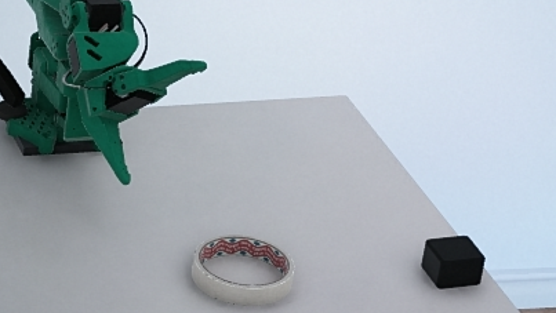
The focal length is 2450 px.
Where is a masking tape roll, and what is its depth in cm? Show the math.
Position in the image: (280, 257)
Endpoints: (193, 263), (292, 277)
Span in pixels = √((292 − 193)² + (277 − 263)²) = 100 px
Physical span ≈ 8.9 cm
Depth = focal length × physical span / span in pixels = 2450 × 8.9 / 100 = 218.1 cm
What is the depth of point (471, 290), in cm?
225.3
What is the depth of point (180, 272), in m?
2.214
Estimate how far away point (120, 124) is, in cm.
244.5
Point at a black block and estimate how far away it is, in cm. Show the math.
Position in the image: (451, 254)
Endpoints: (421, 265), (485, 258)
Span in pixels = √((485 − 421)² + (265 − 258)²) = 64 px
Physical span ≈ 6.2 cm
Depth = focal length × physical span / span in pixels = 2450 × 6.2 / 64 = 237.3 cm
